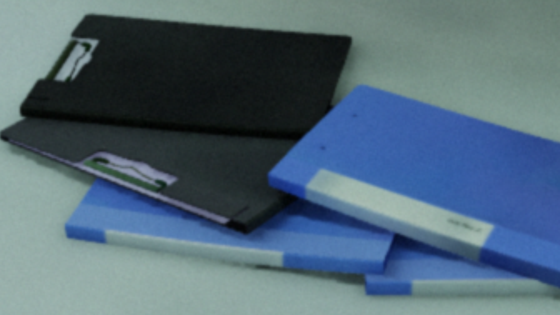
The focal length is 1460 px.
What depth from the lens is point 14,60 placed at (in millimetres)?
1665

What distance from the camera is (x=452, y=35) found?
1.70 meters

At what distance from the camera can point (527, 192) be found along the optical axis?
4.613ft

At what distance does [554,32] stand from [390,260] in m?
0.48

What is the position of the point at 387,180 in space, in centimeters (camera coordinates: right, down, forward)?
(10.2, 2.2, 139.5)

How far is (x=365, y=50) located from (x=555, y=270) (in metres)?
0.46

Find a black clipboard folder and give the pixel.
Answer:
(234, 167)

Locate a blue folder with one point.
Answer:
(542, 212)

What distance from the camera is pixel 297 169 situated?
1.40 meters

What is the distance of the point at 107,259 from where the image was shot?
1.38 m

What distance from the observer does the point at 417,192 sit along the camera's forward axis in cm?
138.4

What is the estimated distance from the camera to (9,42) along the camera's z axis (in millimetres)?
1698

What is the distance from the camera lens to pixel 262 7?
1.76 m

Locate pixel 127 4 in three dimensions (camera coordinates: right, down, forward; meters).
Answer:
(-0.183, -0.184, 1.767)
